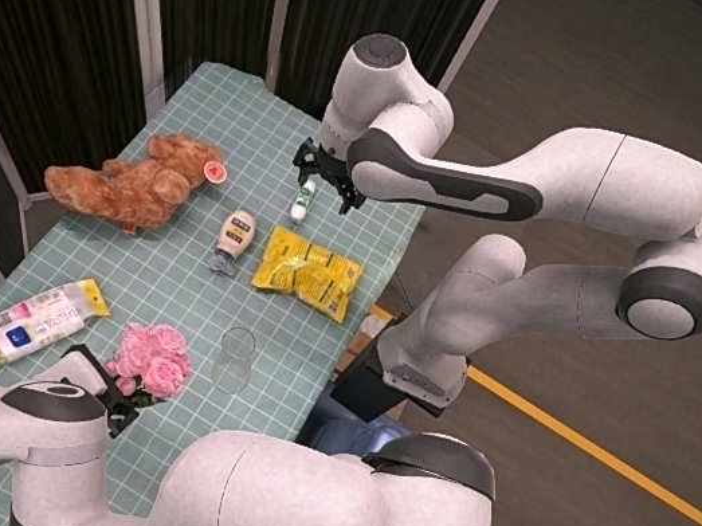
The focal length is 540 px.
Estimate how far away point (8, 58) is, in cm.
147.0
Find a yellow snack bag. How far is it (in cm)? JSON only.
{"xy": [298, 260], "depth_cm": 127.0}
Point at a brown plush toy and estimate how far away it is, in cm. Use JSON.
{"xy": [145, 200], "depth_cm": 120.9}
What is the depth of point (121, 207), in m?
1.166
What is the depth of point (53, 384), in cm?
60.7
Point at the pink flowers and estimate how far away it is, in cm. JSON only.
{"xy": [146, 353], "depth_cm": 79.0}
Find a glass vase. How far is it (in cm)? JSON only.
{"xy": [227, 371], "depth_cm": 104.2}
